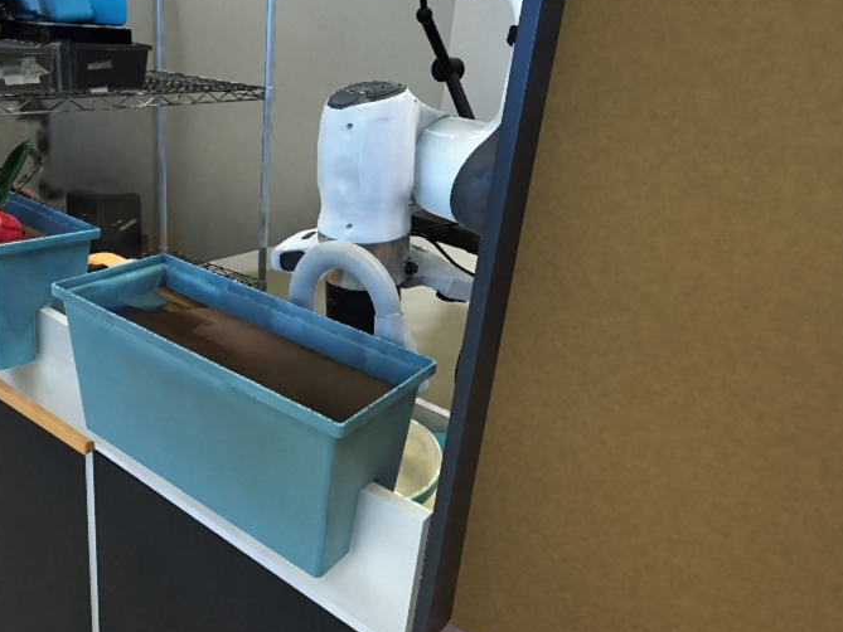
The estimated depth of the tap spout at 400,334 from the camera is 18in.
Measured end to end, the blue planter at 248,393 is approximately 10in.
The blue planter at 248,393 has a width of 6in.
